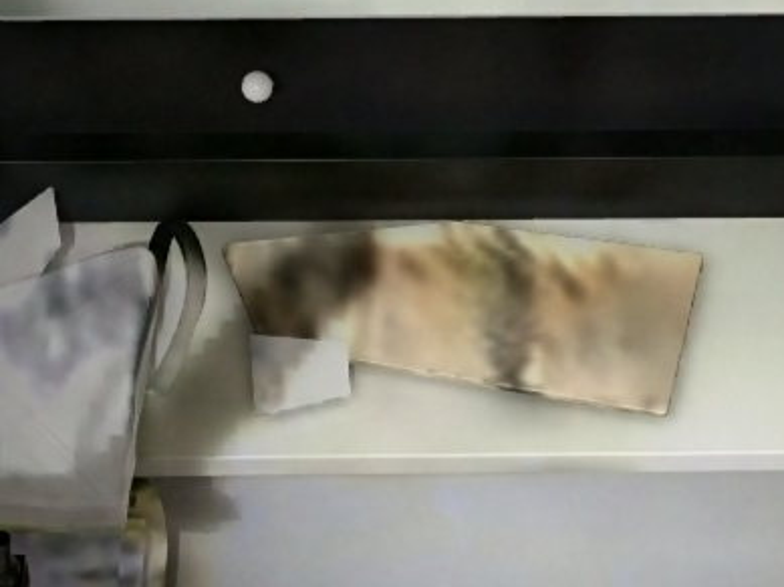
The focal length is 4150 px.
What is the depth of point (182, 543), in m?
2.382
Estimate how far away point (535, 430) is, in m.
2.295
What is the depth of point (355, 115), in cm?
232.3
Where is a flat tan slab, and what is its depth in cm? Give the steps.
Pixel: (329, 293)
Endpoints: (249, 319), (688, 319)
Apparent size = 688 - 249 = 439 px
True size: about 24.6 cm
Depth = focal length * true size / apparent size = 4150 * 24.6 / 439 = 232.6 cm
